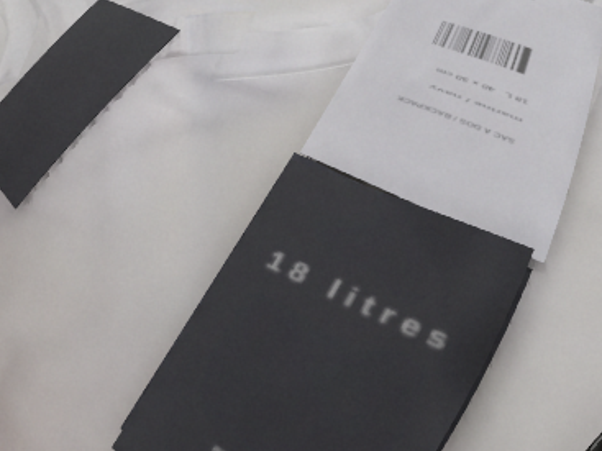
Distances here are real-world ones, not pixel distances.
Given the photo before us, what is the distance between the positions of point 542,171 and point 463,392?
0.200 feet

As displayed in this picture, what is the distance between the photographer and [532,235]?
10.8 cm

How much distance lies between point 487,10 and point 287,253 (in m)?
0.105

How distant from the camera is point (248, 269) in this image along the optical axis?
0.121 meters

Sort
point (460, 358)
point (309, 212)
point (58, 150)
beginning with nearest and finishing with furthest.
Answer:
point (460, 358)
point (309, 212)
point (58, 150)

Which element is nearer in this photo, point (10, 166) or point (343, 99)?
point (343, 99)

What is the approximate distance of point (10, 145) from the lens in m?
0.177

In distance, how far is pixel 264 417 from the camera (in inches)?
4.16

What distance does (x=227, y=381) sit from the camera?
0.111 m

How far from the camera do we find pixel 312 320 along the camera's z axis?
11.2cm

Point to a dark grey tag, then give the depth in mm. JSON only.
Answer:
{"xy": [59, 105], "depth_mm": 177}

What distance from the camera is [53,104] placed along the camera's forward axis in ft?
0.587

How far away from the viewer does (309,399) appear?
10.5 cm

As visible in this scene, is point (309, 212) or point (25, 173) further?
point (25, 173)

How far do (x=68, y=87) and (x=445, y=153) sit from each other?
159 mm

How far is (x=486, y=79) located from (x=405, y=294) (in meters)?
0.070

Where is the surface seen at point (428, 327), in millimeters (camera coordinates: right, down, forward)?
(30, 24, 104)

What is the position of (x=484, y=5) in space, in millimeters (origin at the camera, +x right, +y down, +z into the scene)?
(64, -73, 138)
